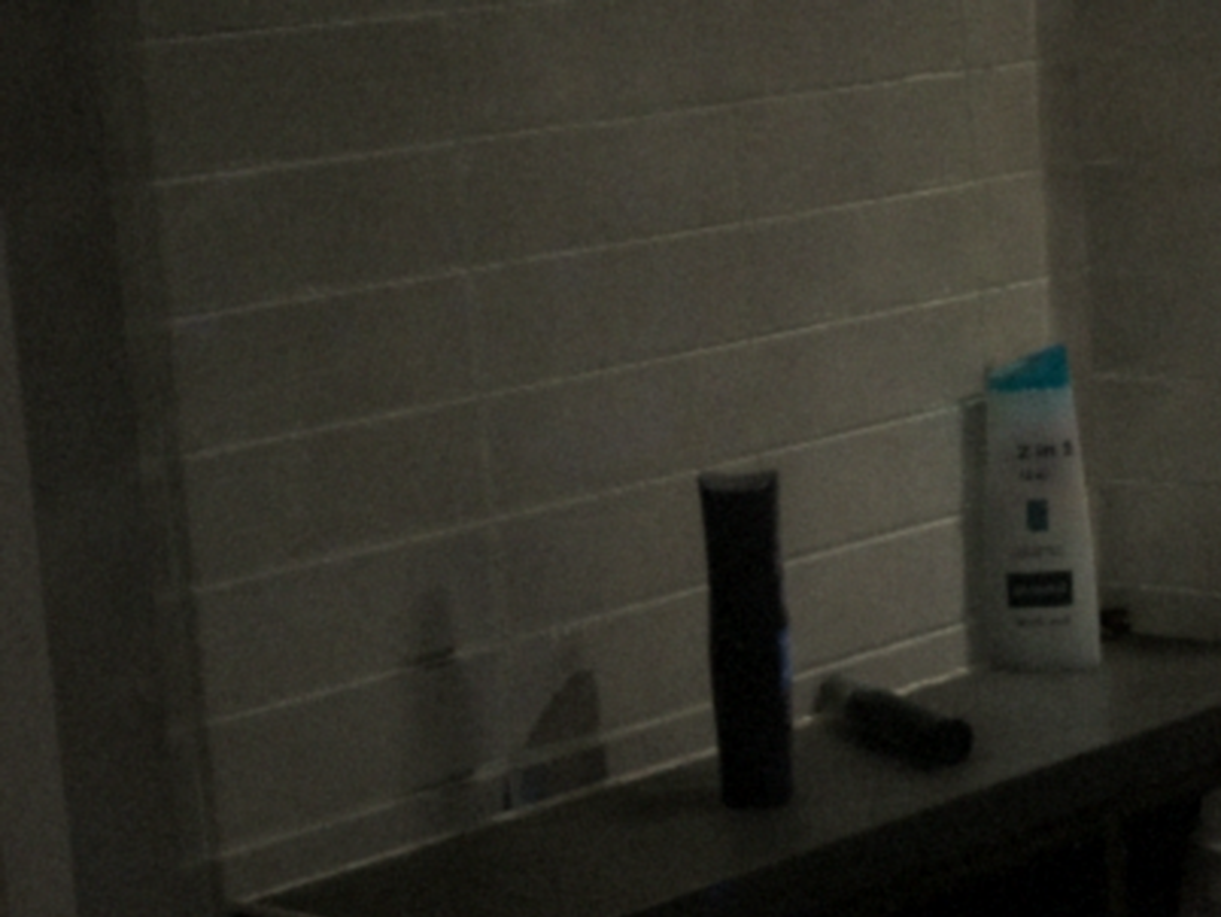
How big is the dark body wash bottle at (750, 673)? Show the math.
Actual span ≈ 19.9 cm
Opposite edges: (740, 470), (758, 807)
Apparent span = √((758 − 740)² + (807 − 470)²) = 337 px
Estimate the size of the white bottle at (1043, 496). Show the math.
Actual span ≈ 22.0 cm
Opposite edges: (1043, 349), (1043, 673)
Apparent span = 673 − 349 = 324 px
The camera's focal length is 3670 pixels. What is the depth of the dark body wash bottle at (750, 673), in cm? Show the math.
Distance from the camera = focal length × actual span / apparent span = 3670 × 19.9 / 337 = 216.7 cm
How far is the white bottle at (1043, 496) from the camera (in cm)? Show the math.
Distance from the camera = focal length × actual span / apparent span = 3670 × 22.0 / 324 = 249.2 cm
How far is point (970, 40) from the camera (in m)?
2.45
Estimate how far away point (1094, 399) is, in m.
2.58
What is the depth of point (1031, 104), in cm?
250.6
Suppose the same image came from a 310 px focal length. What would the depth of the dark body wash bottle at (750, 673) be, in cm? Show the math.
Distance from the camera = focal length × actual span / apparent span = 310 × 19.9 / 337 = 18.3 cm
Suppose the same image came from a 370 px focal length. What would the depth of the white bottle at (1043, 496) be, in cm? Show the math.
Distance from the camera = focal length × actual span / apparent span = 370 × 22.0 / 324 = 25.1 cm
